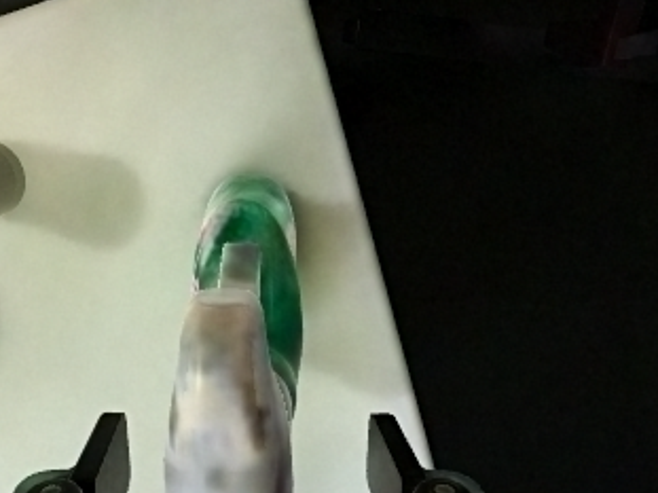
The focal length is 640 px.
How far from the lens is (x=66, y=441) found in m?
0.406

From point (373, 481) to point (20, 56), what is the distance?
32.0cm

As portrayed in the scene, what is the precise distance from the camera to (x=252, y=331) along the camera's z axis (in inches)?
5.56

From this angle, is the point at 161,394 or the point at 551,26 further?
the point at 551,26

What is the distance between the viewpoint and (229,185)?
37.6 cm

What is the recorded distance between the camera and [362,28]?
1.219 meters

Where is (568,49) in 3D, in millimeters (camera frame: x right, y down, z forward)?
(204, -169, 607)

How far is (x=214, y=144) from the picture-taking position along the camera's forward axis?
15.13 inches

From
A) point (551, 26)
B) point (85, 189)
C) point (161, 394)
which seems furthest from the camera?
point (551, 26)

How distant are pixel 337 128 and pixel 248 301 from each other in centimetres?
26.3

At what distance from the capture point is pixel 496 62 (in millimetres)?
1257

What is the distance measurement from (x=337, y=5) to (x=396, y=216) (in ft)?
1.415

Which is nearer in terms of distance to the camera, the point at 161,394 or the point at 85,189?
the point at 85,189

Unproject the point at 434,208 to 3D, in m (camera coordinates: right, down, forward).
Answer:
(0.214, -0.076, 1.391)

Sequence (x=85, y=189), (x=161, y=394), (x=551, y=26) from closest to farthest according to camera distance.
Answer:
(x=85, y=189)
(x=161, y=394)
(x=551, y=26)

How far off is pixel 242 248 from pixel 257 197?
0.150m

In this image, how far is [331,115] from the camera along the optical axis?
390 millimetres

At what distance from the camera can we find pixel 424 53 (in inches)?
48.83

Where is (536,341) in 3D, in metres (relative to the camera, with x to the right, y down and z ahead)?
(0.451, 0.215, 1.476)

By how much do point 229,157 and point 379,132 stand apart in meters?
0.988

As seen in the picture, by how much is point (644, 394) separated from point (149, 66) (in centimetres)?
148.3

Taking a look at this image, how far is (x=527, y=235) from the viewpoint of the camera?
4.680 ft

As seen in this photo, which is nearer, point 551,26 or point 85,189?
point 85,189
